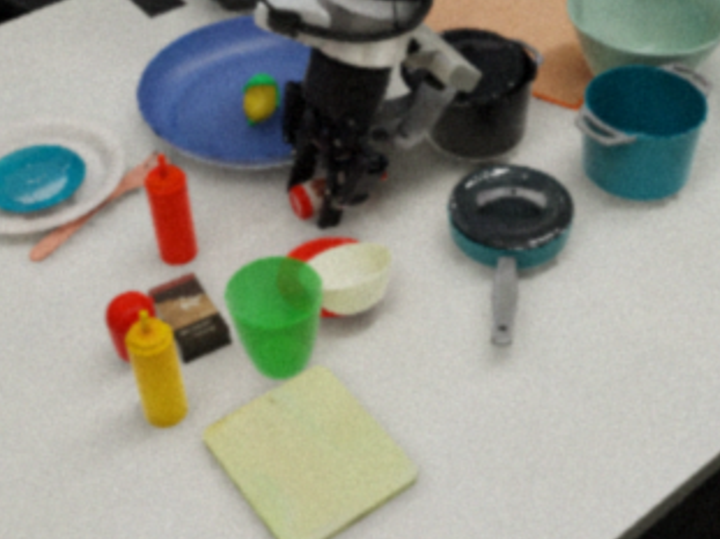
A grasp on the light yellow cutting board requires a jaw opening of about 4.6 inches.
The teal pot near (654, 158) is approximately 4.4 inches in width.
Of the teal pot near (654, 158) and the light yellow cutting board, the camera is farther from the teal pot.
